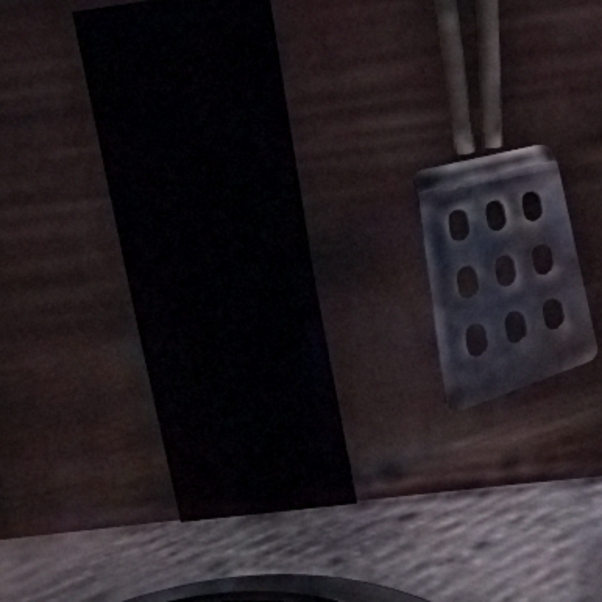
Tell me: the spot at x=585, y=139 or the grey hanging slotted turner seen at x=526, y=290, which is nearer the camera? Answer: grey hanging slotted turner seen at x=526, y=290
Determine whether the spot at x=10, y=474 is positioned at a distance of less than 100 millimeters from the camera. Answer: No.
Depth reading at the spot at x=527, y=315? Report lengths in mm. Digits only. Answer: 150
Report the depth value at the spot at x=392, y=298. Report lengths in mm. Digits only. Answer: 206
